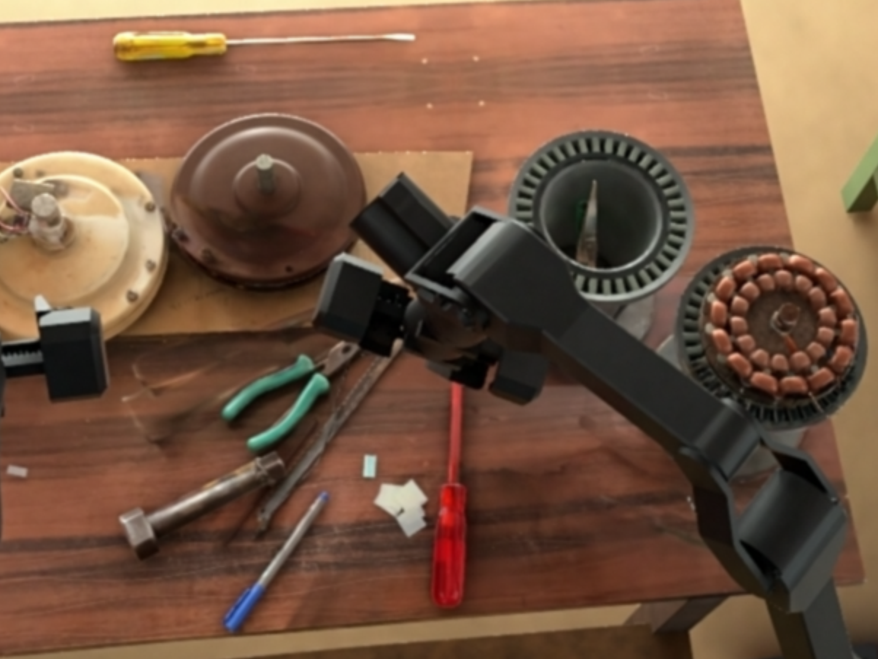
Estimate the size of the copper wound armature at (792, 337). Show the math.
Real size ≈ 12.6 cm
Edge pixels: (710, 285), (847, 372)
Size in pixels = √((847 - 710)² + (372 - 285)²) = 162 px
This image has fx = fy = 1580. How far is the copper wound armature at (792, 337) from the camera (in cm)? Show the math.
Depth = focal length × real size / size in pixels = 1580 × 12.6 / 162 = 122.9 cm
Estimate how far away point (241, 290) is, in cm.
144.4
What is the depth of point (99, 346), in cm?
106.3
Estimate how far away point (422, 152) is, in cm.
151.5
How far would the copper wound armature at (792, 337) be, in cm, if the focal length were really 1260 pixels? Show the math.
Depth = focal length × real size / size in pixels = 1260 × 12.6 / 162 = 98.0 cm
